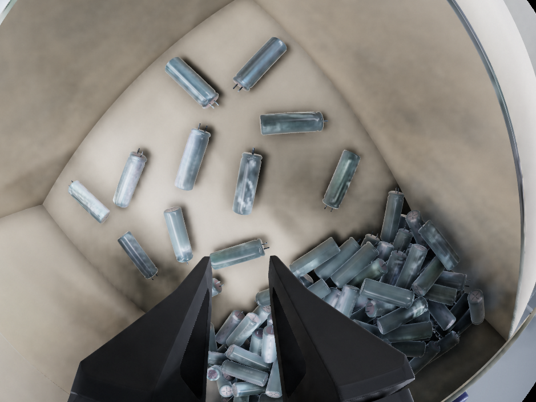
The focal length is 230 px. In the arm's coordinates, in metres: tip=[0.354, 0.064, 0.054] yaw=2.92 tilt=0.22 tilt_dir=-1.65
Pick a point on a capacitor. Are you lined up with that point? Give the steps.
Capacitor: at (250, 166)
Where the gripper would land: (242, 217)
Gap right in the picture: about 0.006 m
Gap up in the picture: about 0.039 m
Picture right, in the arm's axes = (cos(yaw), sin(yaw)) = (cos(2.92), sin(2.92)) = (-0.976, 0.220)
Picture up, in the arm's axes = (-sin(yaw), cos(yaw)) = (-0.220, -0.976)
Move = gap right * picture right + gap up * picture up = 0.006 * (-0.976, 0.220) + 0.039 * (-0.220, -0.976) = (-0.014, -0.037) m
Target = tip + move = (0.354, 0.064) + (-0.014, -0.037) = (0.340, 0.027) m
Distance to move = sqrt((-0.014)^2 + (-0.037)^2) = 0.040 m
Lined up (within 0.02 m)? 0.040 >= 0.02, so no
